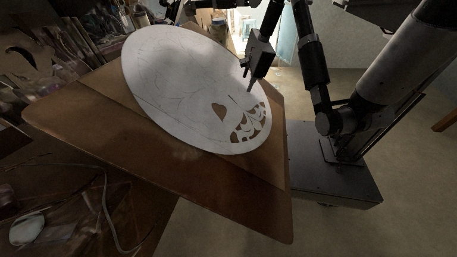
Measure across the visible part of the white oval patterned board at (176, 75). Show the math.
Physical span ≈ 56.7 cm
Edge pixels: (127, 38), (264, 141)
Apparent span = √((264 − 127)² + (141 − 38)²) = 171 px
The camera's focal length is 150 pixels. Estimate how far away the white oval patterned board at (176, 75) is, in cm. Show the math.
Depth = focal length × physical span ÷ apparent span = 150 × 56.7 ÷ 171 = 49.7 cm
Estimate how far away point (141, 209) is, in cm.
35.4
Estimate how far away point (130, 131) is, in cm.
33.5
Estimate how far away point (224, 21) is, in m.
0.86
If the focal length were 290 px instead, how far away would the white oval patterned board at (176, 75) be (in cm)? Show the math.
Depth = focal length × physical span ÷ apparent span = 290 × 56.7 ÷ 171 = 96.2 cm
